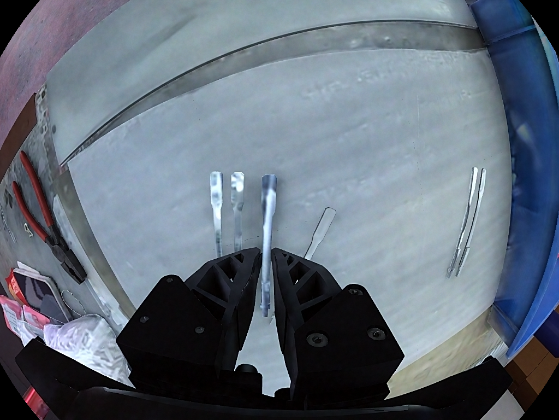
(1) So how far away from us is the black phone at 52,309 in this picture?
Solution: The black phone at 52,309 is at a depth of 0.157 meters.
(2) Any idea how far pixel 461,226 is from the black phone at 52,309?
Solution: The actual distance between pixel 461,226 and the black phone at 52,309 is close to 0.476 meters.
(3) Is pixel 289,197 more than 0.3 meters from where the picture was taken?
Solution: No
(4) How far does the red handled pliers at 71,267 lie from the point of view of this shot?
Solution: The red handled pliers at 71,267 sits 0.139 meters from the camera.
